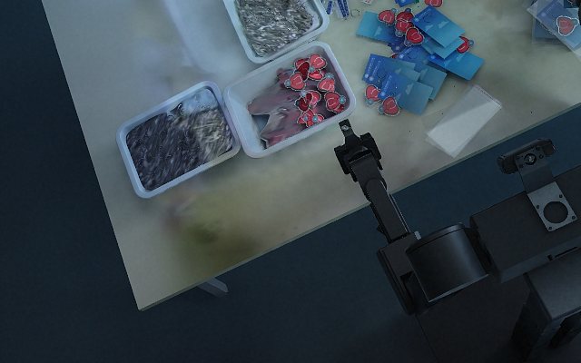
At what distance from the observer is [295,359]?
8.381ft

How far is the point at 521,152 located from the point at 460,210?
4.506ft

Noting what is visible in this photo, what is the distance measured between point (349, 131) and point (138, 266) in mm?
707

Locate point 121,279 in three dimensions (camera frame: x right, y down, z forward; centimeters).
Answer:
(-66.1, 38.1, 281.8)

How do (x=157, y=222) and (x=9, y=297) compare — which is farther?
(x=9, y=297)

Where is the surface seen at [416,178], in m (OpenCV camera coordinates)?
(0.329, -0.008, 1.887)

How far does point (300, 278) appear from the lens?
264.5 cm

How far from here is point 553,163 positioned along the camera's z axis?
8.375 feet

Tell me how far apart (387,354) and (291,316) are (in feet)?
1.202

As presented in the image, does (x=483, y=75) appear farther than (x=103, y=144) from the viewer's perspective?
No

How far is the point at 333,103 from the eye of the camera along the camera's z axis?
192.9 cm

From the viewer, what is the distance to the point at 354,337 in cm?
253.0

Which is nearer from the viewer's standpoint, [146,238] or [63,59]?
[146,238]

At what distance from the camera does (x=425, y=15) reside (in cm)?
200.9

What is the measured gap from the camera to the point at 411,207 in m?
2.627

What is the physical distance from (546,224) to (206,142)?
1015 mm

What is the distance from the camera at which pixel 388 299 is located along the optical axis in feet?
8.338
